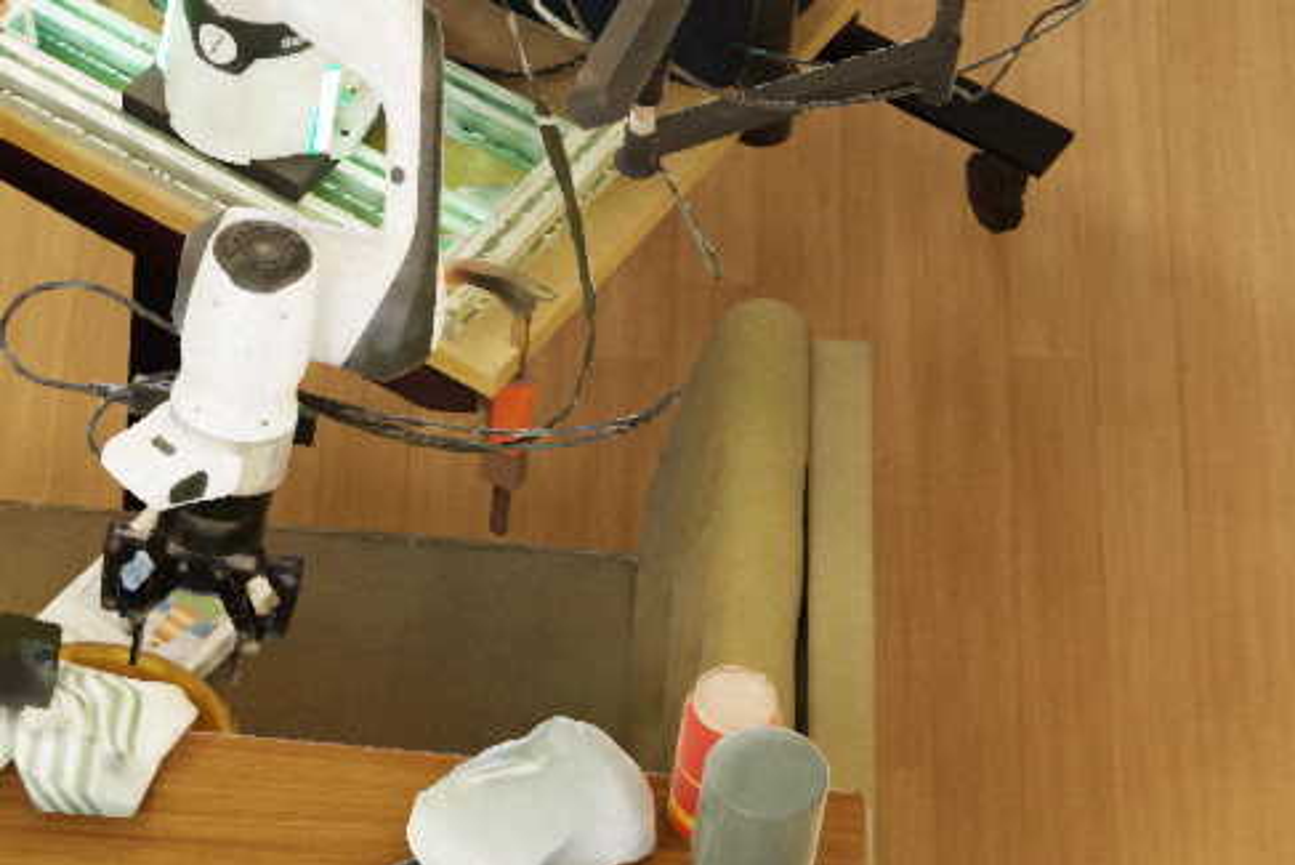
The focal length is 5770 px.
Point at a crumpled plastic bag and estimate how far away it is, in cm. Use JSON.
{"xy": [477, 815], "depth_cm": 369.7}
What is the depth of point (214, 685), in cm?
464.8
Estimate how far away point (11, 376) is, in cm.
547.8
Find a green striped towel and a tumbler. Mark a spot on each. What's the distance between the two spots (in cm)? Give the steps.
Green striped towel: pixel (54, 762), depth ≈ 370.4 cm
Tumbler: pixel (761, 861), depth ≈ 362.3 cm
Gap across the image ≈ 45.9 cm
Depth gap = 370.4 − 362.3 = 8.1 cm
Total distance = √(gap across the image² + depth gap²) = √(45.9² + 8.1²) = 46.6 cm
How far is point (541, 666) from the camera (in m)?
4.710
